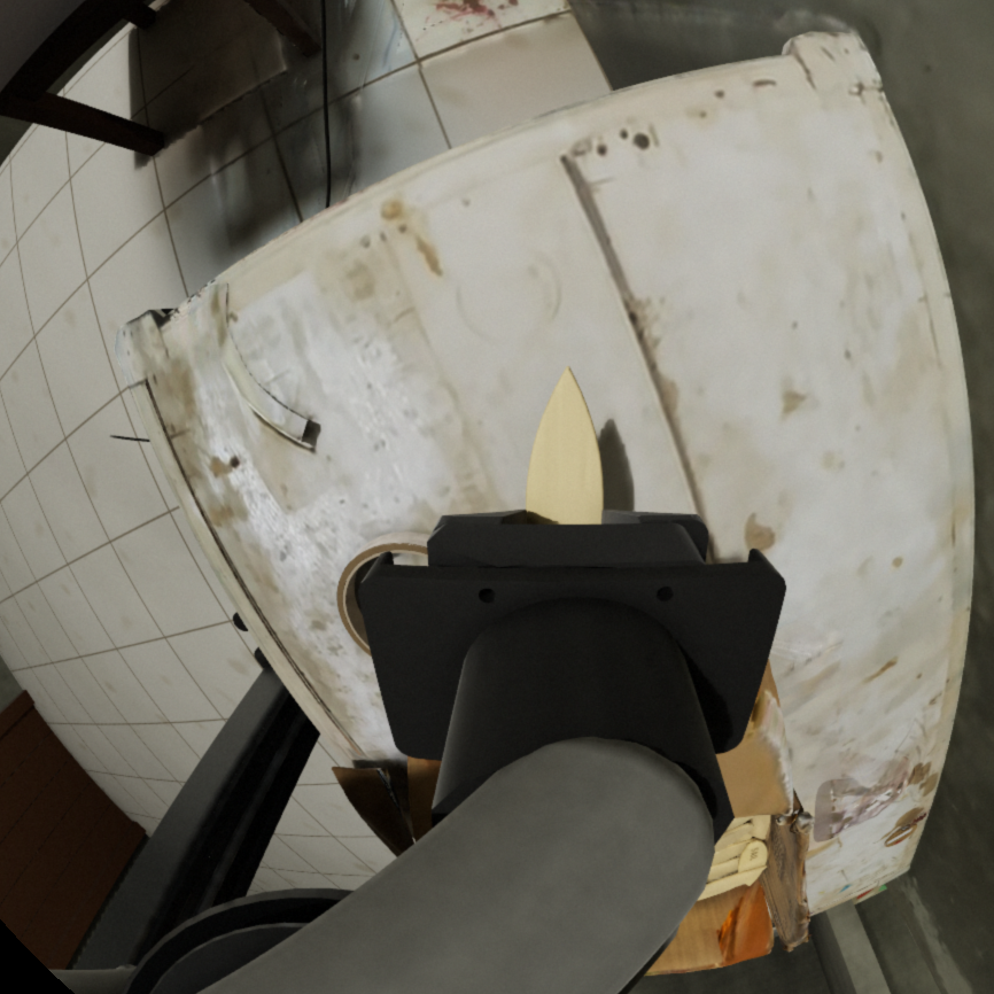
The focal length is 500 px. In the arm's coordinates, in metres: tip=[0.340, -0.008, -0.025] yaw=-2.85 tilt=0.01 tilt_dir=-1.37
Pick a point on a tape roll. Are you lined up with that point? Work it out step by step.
Tape roll: pixel (365, 553)
Spot straight below the gripper: (560, 478)
Gap right in the picture ≈ -0.110 m
Gap up in the picture ≈ -0.040 m
Picture right, in the arm's axes = (cos(yaw), sin(yaw)) = (cos(-2.85), sin(-2.85)) = (-0.958, -0.287)
Picture up, in the arm's axes = (-sin(yaw), cos(yaw)) = (0.287, -0.958)
Move = gap right × picture right + gap up × picture up = -0.110 × (-0.958, -0.287) + (-0.040) × (0.287, -0.958) = (0.094, 0.070) m
Goal = tip + move = (0.340, -0.008) + (0.094, 0.070) = (0.434, 0.062) m
Length of the move = √(0.094² + 0.070²) = 0.117 m
Lined up (within 0.02 m)? 0.117 ≥ 0.02, so no
